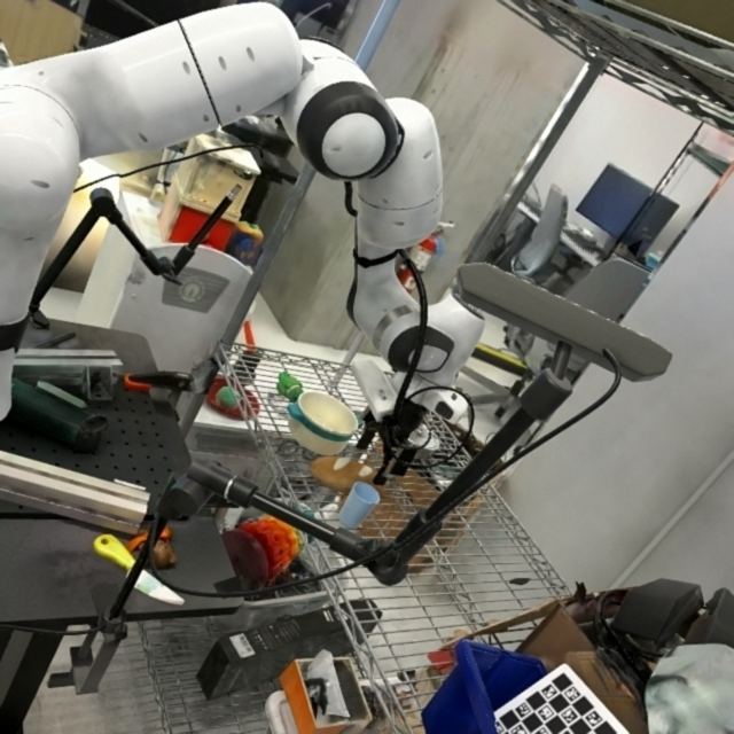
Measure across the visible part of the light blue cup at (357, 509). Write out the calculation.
Actual size ≈ 7.9 cm
Edge pixels: (348, 528), (370, 485)
Apparent size = √((370 − 348)² + (528 − 485)²) = 48 px
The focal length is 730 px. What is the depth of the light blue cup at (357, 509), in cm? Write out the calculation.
Distance = focal length × actual size ÷ apparent size = 730 × 7.9 ÷ 48 = 120.1 cm
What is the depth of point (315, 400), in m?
1.42
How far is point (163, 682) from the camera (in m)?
1.65
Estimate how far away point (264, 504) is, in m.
0.69
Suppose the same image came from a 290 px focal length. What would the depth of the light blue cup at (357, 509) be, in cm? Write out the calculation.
Distance = focal length × actual size ÷ apparent size = 290 × 7.9 ÷ 48 = 47.7 cm
